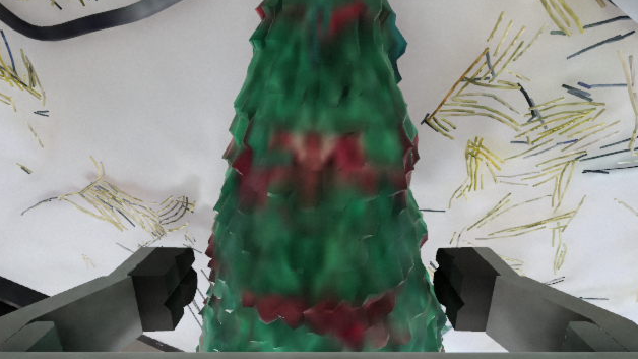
estimated depth of the cord seen at (50,33): 4.1 inches
point (275,213) range from camera: 2.8 inches
straight-line distance point (275,213) to the cord seen at (50,33): 4.2 inches
